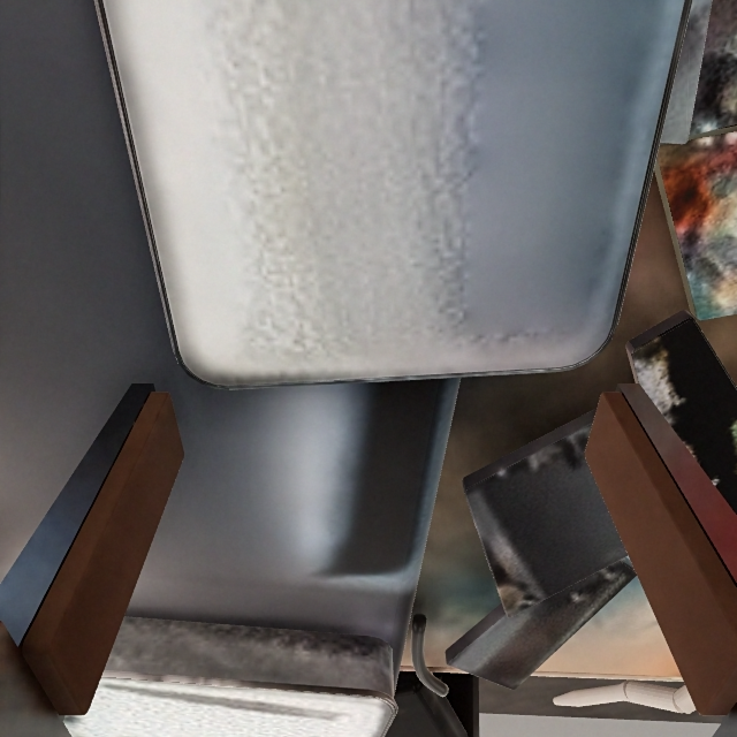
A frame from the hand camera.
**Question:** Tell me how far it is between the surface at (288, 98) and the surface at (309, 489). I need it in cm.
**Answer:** roughly 7.6 cm

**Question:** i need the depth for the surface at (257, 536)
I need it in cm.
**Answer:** roughly 13.1 cm

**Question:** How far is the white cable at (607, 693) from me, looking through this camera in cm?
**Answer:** roughly 24.8 cm

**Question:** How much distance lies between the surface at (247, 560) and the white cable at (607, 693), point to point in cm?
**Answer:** roughly 19.5 cm

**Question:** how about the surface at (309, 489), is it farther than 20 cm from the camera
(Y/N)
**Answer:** N

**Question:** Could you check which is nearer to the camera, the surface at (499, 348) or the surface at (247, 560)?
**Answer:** the surface at (499, 348)

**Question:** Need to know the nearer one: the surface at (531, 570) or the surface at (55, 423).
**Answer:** the surface at (55, 423)

